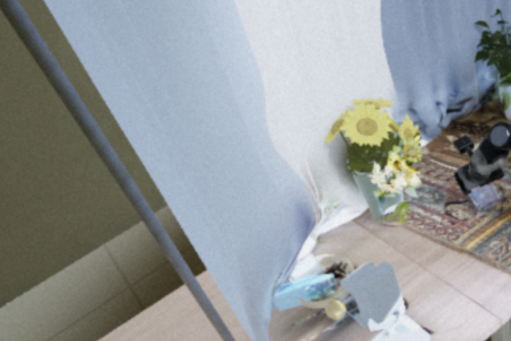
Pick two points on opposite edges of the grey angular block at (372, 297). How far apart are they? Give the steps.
Physical span: about 14.6 cm
Opposite edges: (359, 266), (383, 321)
Span in pixels = sqrt((383 - 359)^2 + (321 - 266)^2) = 60 px
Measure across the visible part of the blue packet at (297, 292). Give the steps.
Physical span: about 17.8 cm
Opposite edges: (274, 301), (335, 279)
Span in pixels = sqrt((335 - 274)^2 + (301 - 279)^2) = 65 px
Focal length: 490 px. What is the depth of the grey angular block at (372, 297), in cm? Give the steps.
Distance = focal length * physical span / span in pixels = 490 * 14.6 / 60 = 119.2 cm
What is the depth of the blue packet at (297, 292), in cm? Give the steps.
Distance = focal length * physical span / span in pixels = 490 * 17.8 / 65 = 134.2 cm
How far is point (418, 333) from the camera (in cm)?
116.5
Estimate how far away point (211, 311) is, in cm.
96.8
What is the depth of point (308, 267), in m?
1.379
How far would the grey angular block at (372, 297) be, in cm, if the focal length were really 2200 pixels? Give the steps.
Distance = focal length * physical span / span in pixels = 2200 * 14.6 / 60 = 535.3 cm
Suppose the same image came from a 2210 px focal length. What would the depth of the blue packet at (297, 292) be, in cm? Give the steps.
Distance = focal length * physical span / span in pixels = 2210 * 17.8 / 65 = 605.2 cm
